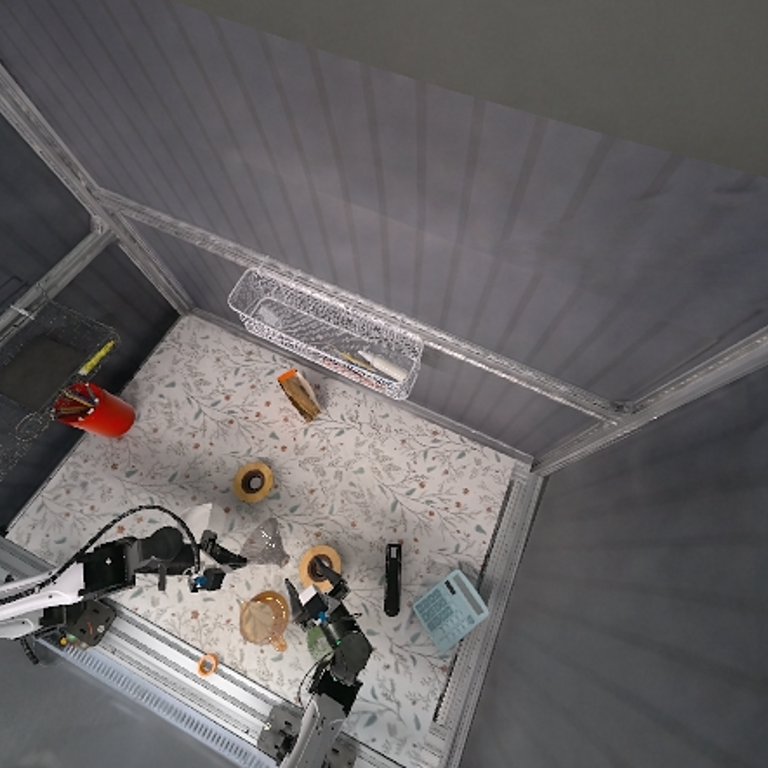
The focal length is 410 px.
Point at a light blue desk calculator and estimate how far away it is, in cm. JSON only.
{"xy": [459, 605], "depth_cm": 96.7}
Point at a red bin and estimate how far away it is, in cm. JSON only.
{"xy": [110, 407], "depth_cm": 105.1}
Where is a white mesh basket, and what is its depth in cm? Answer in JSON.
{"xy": [273, 320], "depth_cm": 91.4}
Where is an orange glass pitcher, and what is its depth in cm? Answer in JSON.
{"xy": [258, 621], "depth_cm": 95.7}
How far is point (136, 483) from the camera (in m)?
1.081
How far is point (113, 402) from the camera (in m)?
1.068
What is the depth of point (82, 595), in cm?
69.3
